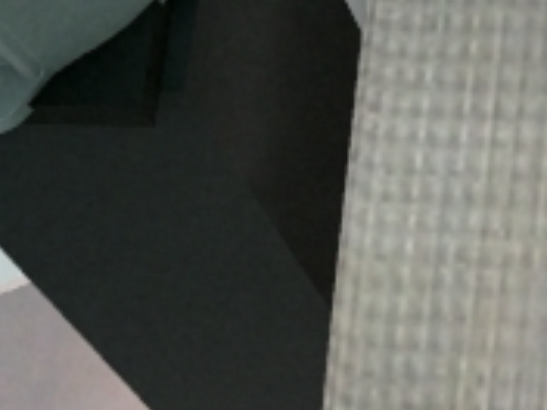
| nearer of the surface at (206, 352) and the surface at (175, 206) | the surface at (175, 206) |
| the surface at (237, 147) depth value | 3.9 feet |
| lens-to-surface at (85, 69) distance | 3.6 feet |
